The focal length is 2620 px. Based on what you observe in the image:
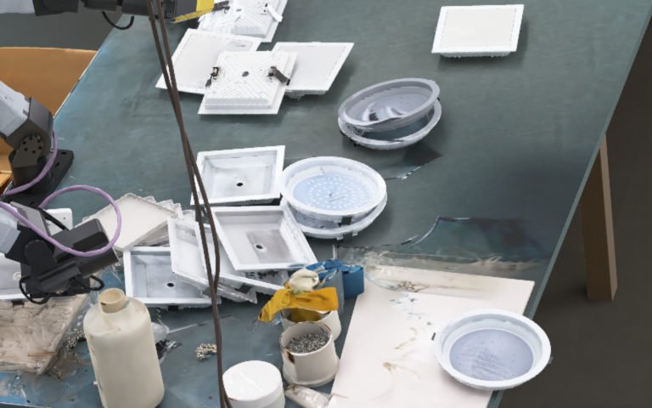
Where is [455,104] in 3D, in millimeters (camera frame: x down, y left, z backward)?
(-169, -219, -4442)

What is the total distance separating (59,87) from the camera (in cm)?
517.3

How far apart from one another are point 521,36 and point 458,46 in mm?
130

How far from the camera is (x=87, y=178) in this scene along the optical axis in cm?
440.0

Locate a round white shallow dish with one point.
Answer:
(520, 357)

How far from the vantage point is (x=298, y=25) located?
4.71m

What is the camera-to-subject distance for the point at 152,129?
4496 mm

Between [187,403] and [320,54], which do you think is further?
[320,54]

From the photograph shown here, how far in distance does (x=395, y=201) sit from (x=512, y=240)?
8.95 inches

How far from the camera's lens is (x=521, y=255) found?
408.1 cm

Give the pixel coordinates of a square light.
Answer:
[483,50]

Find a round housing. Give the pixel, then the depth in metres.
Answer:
(368, 111), 4.392 metres

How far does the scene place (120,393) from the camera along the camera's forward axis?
151.71 inches

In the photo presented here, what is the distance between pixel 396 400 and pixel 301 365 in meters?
0.15

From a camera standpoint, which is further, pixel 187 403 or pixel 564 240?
pixel 564 240

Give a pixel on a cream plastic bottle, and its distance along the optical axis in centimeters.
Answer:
(112, 336), 379.1 centimeters

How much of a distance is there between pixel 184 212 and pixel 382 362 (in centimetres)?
52.5

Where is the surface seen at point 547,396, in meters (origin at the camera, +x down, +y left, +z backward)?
(0.333, -0.382, -4.533)

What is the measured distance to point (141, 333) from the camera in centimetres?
380.8

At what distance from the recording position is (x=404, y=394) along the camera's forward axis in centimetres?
383.8

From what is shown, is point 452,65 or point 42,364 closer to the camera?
point 42,364
